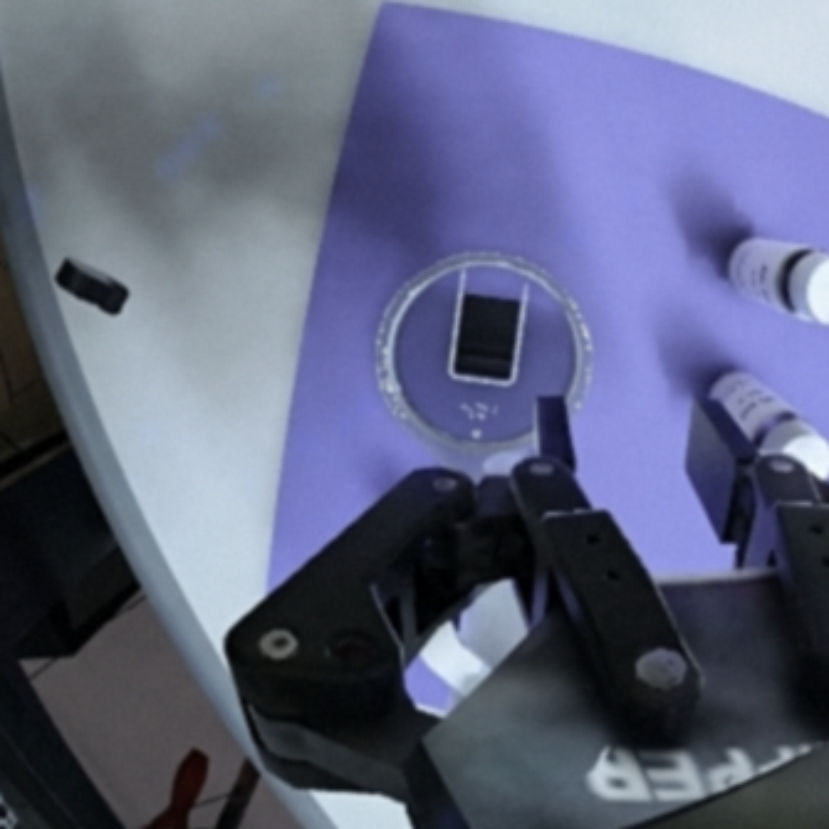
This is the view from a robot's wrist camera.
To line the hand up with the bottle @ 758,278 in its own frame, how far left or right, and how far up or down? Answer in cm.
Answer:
right 5.7 centimetres, then up 3.0 centimetres
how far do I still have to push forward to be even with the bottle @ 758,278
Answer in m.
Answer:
approx. 0.059 metres
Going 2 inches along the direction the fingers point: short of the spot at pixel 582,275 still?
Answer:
yes
